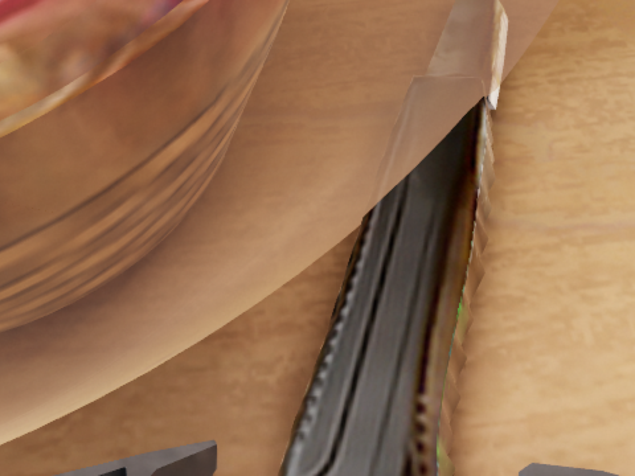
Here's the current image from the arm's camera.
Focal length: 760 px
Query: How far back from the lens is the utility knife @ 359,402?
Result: 0.148 metres
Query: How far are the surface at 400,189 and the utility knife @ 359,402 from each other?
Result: 0.052 metres
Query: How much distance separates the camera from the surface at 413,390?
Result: 0.149 metres
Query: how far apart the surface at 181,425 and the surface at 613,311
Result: 0.099 metres
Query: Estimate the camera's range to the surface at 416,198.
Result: 0.174 metres
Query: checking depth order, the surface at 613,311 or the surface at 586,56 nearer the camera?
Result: the surface at 613,311
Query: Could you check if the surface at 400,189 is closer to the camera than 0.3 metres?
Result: yes
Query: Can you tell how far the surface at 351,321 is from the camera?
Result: 0.158 metres
